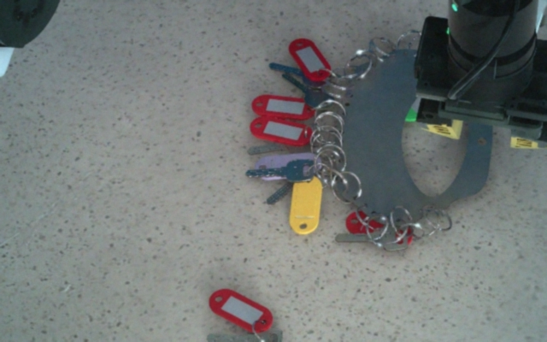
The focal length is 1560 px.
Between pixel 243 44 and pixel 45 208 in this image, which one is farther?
pixel 243 44

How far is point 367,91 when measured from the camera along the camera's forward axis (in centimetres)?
122.4

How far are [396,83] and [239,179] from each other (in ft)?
0.49

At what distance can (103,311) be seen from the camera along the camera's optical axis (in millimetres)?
1113

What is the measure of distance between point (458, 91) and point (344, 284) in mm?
195

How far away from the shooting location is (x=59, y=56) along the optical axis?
1265mm

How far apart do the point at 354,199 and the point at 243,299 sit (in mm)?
118

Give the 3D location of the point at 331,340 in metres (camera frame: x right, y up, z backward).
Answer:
(0.040, -0.119, -1.094)

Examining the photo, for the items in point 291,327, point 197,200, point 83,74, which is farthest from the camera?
point 83,74

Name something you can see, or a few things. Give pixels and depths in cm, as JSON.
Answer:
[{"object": "metal key plate", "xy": [392, 94], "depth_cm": 122.2}, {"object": "red key tag", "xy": [234, 309], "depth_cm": 110.7}]

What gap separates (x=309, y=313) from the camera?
1108 mm

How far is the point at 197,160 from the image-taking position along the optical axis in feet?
3.92

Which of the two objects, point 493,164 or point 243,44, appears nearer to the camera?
point 493,164

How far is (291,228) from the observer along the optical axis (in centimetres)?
115.4

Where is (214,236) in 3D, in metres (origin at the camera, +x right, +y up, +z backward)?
(-0.043, -0.048, -1.151)

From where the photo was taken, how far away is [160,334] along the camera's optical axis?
110.0cm

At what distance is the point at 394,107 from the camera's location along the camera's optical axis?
1.21 meters

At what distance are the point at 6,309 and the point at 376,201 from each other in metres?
0.28
